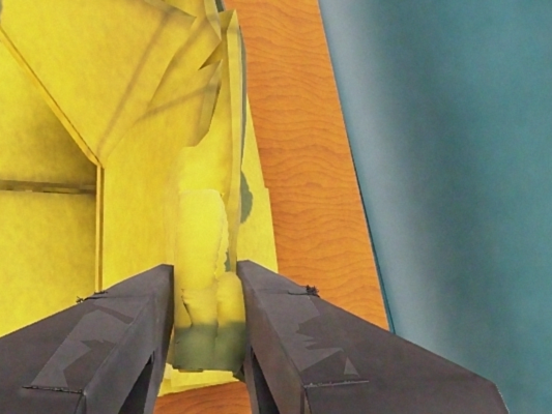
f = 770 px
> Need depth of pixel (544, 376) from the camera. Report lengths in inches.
22.3 inches
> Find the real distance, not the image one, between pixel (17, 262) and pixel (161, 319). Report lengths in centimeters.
14.2 centimeters
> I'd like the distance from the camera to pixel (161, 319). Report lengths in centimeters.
14.6 centimeters
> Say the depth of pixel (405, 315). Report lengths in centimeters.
60.9 centimeters
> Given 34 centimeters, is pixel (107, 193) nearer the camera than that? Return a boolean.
true
